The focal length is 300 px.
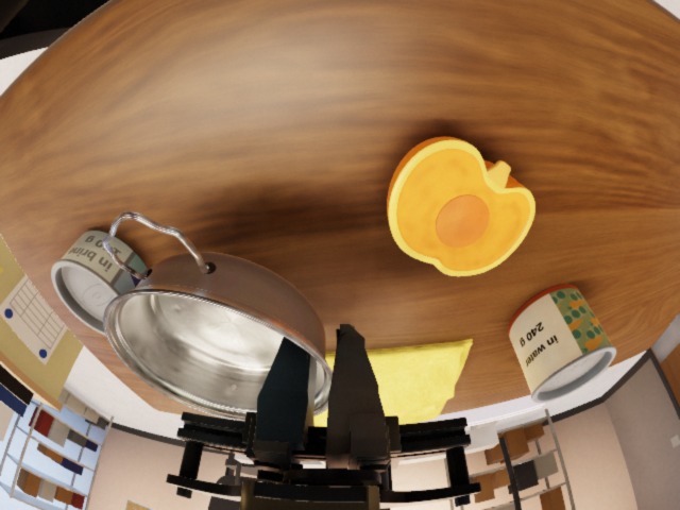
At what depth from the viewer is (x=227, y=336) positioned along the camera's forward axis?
132 mm

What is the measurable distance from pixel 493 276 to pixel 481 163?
0.09m

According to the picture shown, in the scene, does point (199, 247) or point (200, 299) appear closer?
point (200, 299)

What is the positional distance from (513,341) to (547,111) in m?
0.15

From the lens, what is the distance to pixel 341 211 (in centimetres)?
12.8

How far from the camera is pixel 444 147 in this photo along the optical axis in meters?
0.08

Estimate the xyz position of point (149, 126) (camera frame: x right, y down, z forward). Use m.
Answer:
(-0.081, -0.054, 0.099)

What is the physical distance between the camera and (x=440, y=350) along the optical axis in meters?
0.19

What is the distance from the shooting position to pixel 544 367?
13.4cm

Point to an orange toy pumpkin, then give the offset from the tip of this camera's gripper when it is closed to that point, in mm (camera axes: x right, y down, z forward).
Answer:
(458,210), offset (46, -51, -22)

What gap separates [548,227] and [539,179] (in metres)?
0.03

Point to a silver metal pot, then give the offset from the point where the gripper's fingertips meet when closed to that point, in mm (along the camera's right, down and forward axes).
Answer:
(213, 336), offset (-57, 4, 15)

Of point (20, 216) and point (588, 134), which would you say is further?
point (20, 216)

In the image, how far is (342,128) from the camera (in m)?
0.10

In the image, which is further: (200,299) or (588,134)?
(588,134)

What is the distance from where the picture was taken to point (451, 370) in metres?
0.19

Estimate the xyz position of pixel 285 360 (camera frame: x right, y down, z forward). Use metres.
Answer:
(-0.019, 0.036, 0.095)

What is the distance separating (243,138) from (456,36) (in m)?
0.09

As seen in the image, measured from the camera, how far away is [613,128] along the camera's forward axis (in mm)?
92
